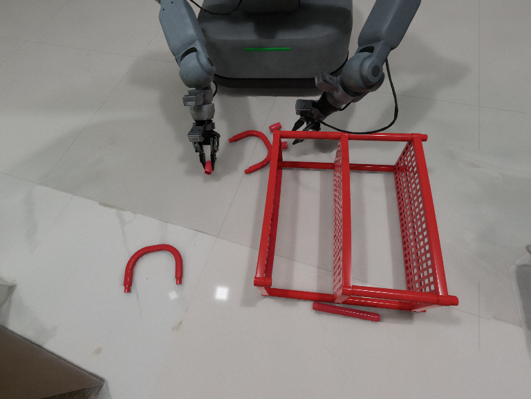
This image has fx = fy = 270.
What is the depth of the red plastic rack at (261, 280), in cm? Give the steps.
Actual size ~ 40.8 cm
Edges: (263, 219), (436, 223)
Size in pixels = sqrt((436 - 263)**2 + (223 - 219)**2) = 173 px
Depth = focal length * actual size / size in pixels = 270 * 40.8 / 173 = 63.7 cm
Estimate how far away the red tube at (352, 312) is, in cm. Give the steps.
Actual size ~ 17.2 cm
Edges: (312, 305), (380, 318)
Size in pixels = sqrt((380 - 312)**2 + (318 - 305)**2) = 69 px
Depth = focal length * actual size / size in pixels = 270 * 17.2 / 69 = 67.3 cm
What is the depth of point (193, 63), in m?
0.746
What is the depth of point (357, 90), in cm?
72.2
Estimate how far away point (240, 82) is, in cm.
106.8
